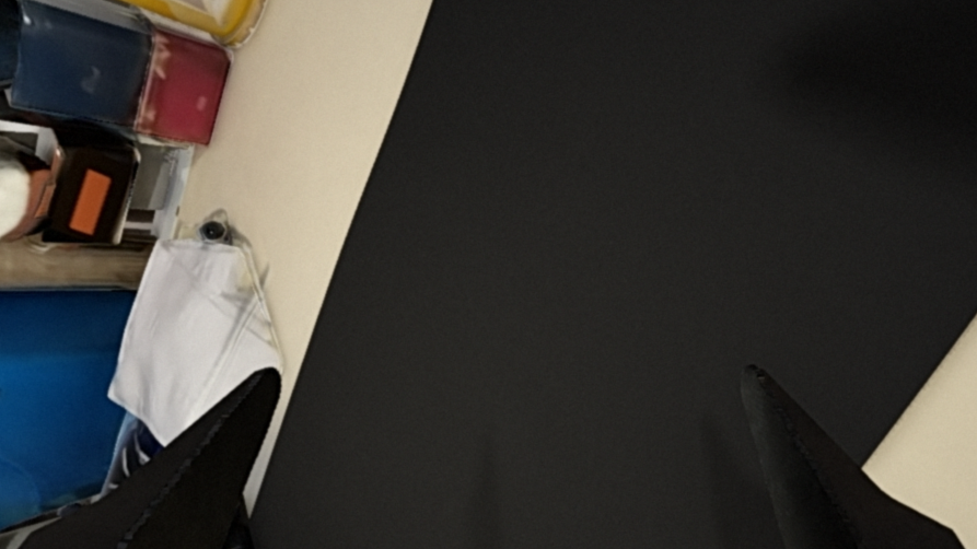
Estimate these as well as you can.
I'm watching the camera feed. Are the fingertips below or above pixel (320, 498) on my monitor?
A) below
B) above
B)

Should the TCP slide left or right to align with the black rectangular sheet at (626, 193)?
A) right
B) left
A)

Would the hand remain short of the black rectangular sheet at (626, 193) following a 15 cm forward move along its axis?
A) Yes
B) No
B)

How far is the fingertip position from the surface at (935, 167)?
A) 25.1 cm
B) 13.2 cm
B)

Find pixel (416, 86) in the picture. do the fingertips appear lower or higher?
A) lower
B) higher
A)

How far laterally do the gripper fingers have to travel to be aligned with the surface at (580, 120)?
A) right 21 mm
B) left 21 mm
A)

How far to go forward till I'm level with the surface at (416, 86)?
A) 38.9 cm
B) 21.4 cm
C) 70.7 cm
B)

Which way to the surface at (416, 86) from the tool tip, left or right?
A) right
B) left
B)

